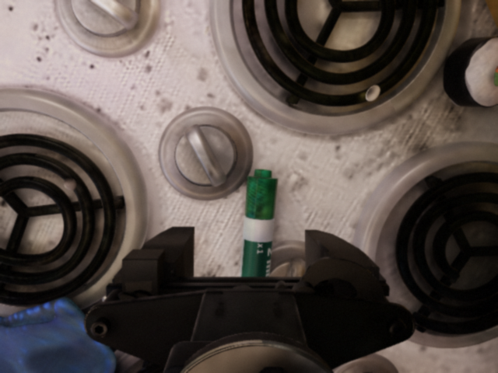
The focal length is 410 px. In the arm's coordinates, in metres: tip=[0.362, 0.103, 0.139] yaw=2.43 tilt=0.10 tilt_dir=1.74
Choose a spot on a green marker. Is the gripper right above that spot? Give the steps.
Green marker: at (256, 266)
Where the gripper would land: (241, 219)
Error right in the picture ≈ 0.006 m
Error up in the picture ≈ -0.021 m
Picture right, in the arm's axes = (cos(yaw), sin(yaw)) = (cos(2.43), sin(2.43)) = (-0.757, 0.653)
Picture up, in the arm's axes = (-sin(yaw), cos(yaw)) = (-0.653, -0.757)
Move = error right × picture right + error up × picture up = 0.006 × (-0.757, 0.653) + (-0.021) × (-0.653, -0.757) = (0.009, 0.020) m
Target = tip + move = (0.362, 0.103) + (0.009, 0.020) = (0.371, 0.123) m
Length of the move = √(0.009² + 0.020²) = 0.022 m
Lined up (within 0.02 m)? 0.022 ≥ 0.02, so no
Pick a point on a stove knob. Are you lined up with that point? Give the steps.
Stove knob: at (210, 153)
Where the gripper would land: (241, 219)
Error right in the picture ≈ -0.019 m
Error up in the picture ≈ 0.043 m
Picture right, in the arm's axes = (cos(yaw), sin(yaw)) = (cos(2.43), sin(2.43)) = (-0.757, 0.653)
Picture up, in the arm's axes = (-sin(yaw), cos(yaw)) = (-0.653, -0.757)
Move = error right × picture right + error up × picture up = -0.019 × (-0.757, 0.653) + 0.043 × (-0.653, -0.757) = (-0.014, -0.045) m
Target = tip + move = (0.362, 0.103) + (-0.014, -0.045) = (0.348, 0.058) m
Length of the move = √((-0.014)² + (-0.045)²) = 0.047 m
Lined up (within 0.02 m)? 0.047 ≥ 0.02, so no
